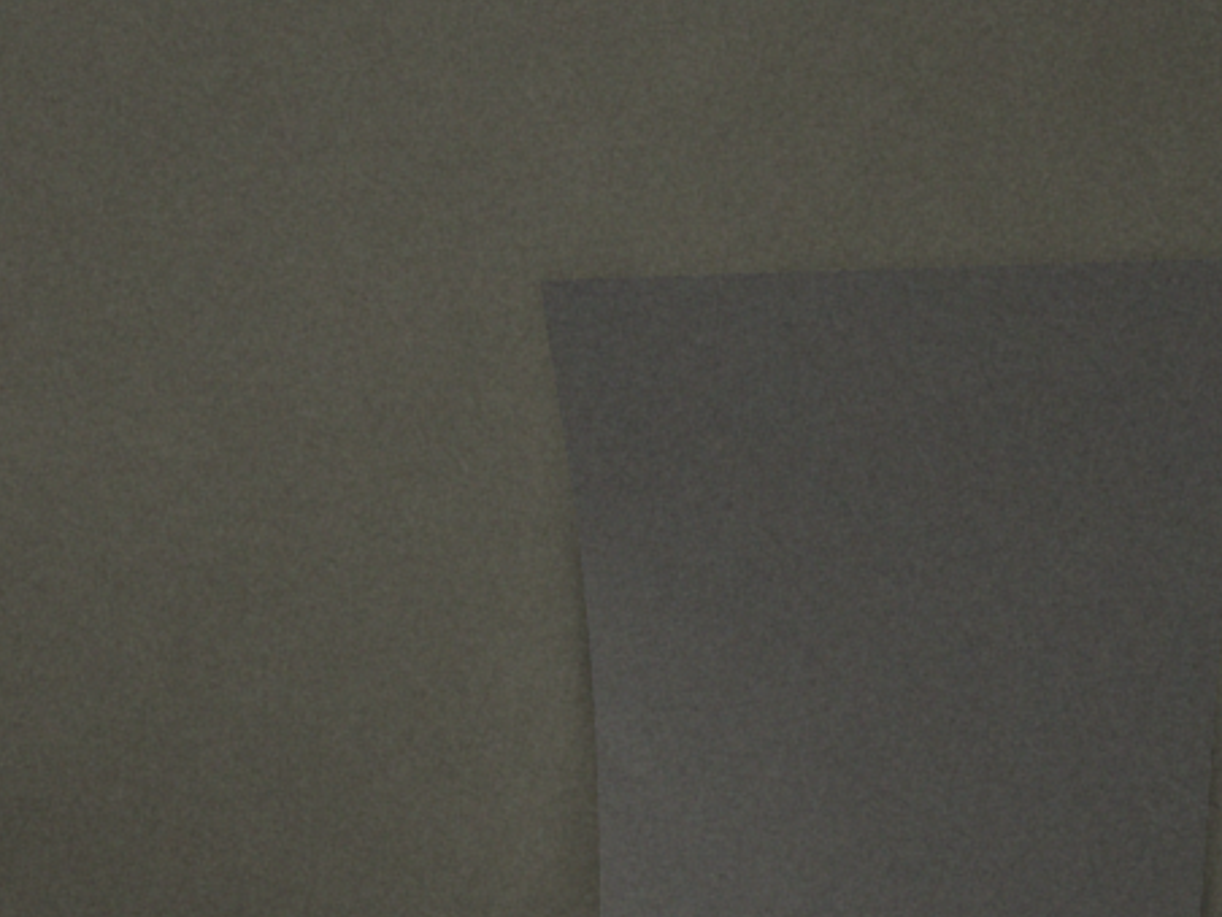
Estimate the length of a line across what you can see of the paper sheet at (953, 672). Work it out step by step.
Real span ≈ 20.4 cm
Opposite edges: (592, 685), (1219, 664)
Apparent span = √((1219 − 592)² + (685 − 664)²) = 627 px
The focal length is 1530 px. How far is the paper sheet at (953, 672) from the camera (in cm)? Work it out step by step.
Depth = focal length × real span ÷ apparent span = 1530 × 20.4 ÷ 627 = 49.8 cm
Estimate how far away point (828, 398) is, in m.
0.472
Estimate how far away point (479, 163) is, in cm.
47.4
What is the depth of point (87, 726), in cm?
66.2
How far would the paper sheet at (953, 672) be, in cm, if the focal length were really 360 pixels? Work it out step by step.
Depth = focal length × real span ÷ apparent span = 360 × 20.4 ÷ 627 = 11.7 cm
